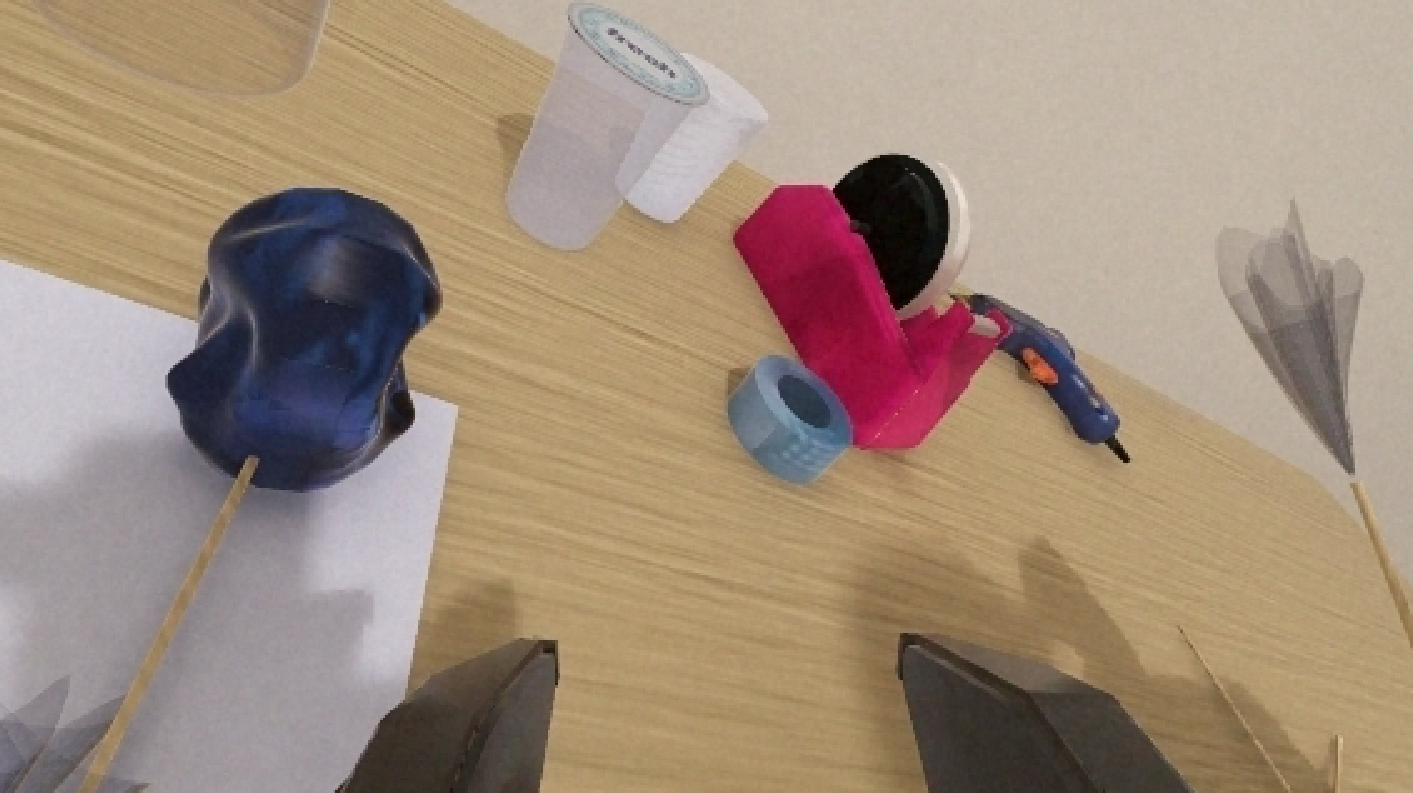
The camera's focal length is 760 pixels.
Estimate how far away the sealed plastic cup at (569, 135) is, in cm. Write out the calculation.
Real span ≈ 10.8 cm
Endpoints: (507, 212), (655, 32)
Span in pixels = √((655 − 507)² + (212 − 32)²) = 233 px
Depth = focal length × real span ÷ span in pixels = 760 × 10.8 ÷ 233 = 35.2 cm
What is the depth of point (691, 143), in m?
0.415
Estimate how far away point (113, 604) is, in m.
0.174
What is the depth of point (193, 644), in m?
0.178
